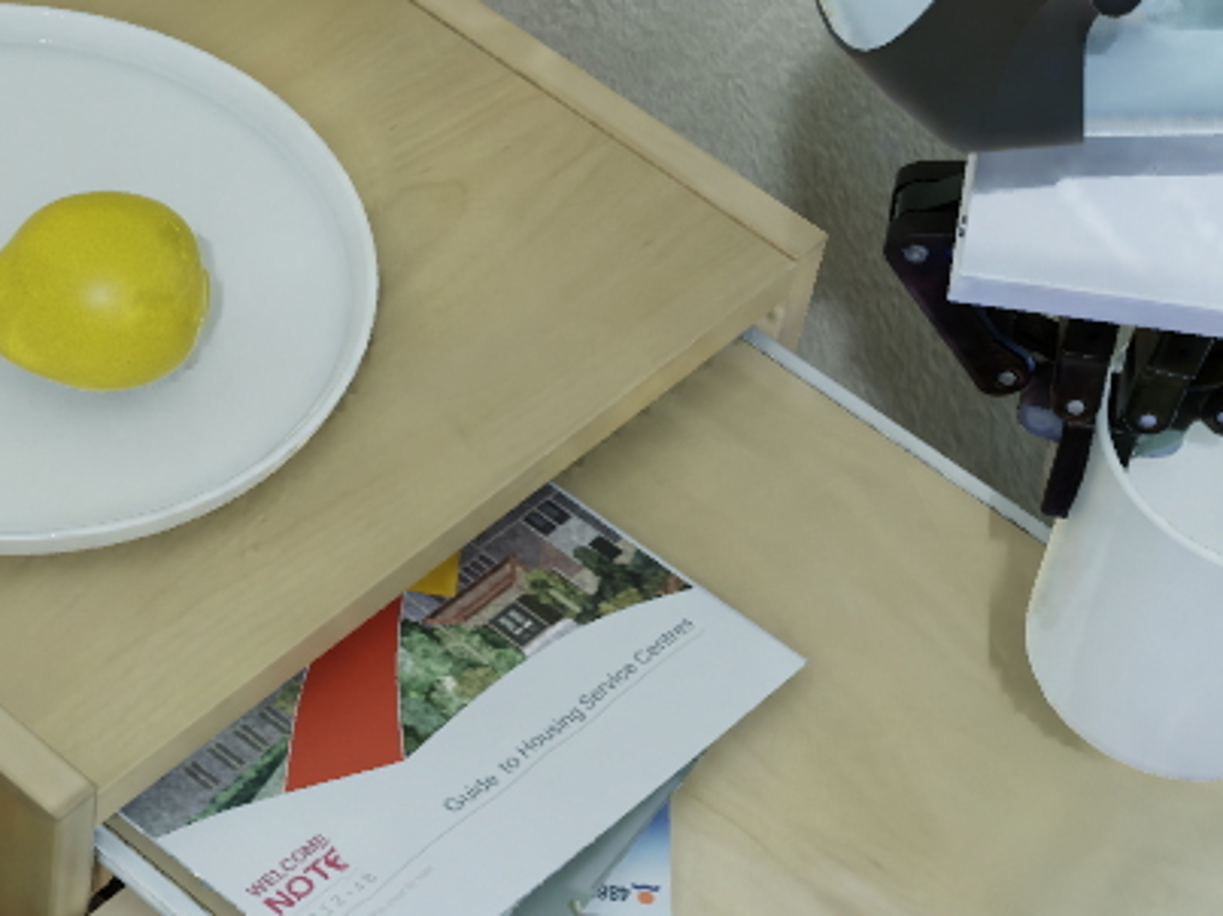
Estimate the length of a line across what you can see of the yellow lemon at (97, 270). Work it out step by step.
Actual size: about 6.7 cm
Endpoints: (97, 191), (97, 390)
Size in the image = 390 - 191 = 199 px
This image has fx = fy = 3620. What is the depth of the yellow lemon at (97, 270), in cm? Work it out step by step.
Depth = focal length * actual size / size in the image = 3620 * 6.7 / 199 = 121.9 cm
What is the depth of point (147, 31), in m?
1.340
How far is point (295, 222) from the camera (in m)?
1.295
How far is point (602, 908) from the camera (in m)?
1.160
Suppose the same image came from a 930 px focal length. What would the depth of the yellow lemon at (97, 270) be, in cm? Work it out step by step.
Depth = focal length * actual size / size in the image = 930 * 6.7 / 199 = 31.3 cm
